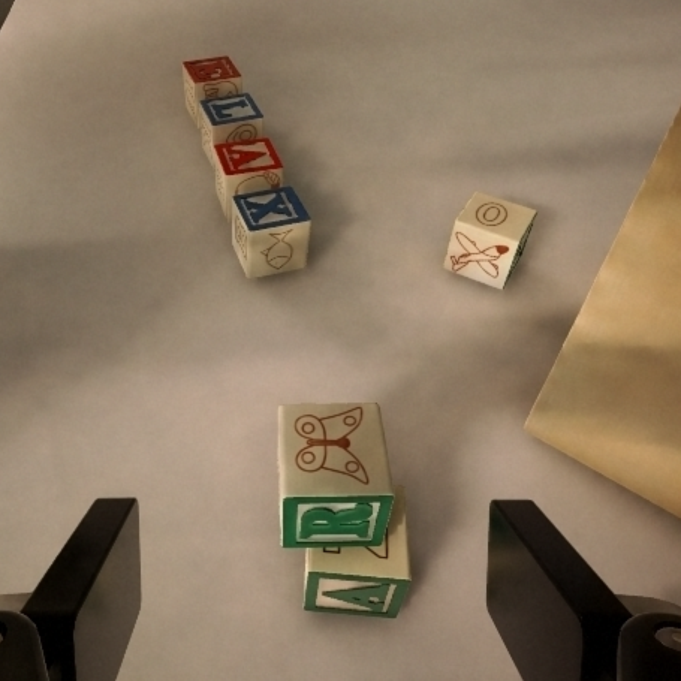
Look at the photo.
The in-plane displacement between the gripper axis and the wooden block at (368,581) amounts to 1.9 centimeters right and 4.4 centimeters down.
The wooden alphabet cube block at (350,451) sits 5.9 centimeters from the gripper's fingertips.
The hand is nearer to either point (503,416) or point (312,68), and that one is point (503,416).
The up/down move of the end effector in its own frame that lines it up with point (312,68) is 16.6 centimeters up.
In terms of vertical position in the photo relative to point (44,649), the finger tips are further up.
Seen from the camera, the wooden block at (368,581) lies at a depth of 18.9 centimeters.
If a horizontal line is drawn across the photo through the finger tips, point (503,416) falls above it.
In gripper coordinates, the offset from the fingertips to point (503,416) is 8.2 centimeters right, 2.0 centimeters down and 14.0 centimeters forward.
